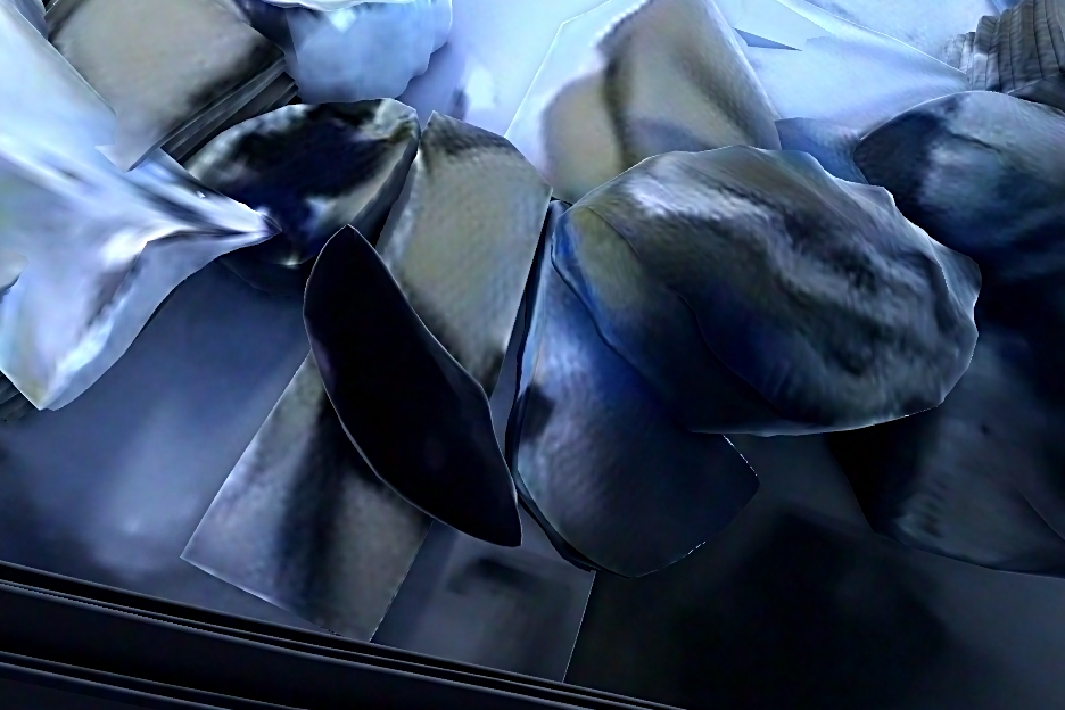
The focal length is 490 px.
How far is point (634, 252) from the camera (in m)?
0.200
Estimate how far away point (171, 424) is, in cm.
22.1
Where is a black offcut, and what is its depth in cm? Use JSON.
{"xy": [437, 415], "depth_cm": 18.0}
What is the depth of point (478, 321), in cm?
22.3
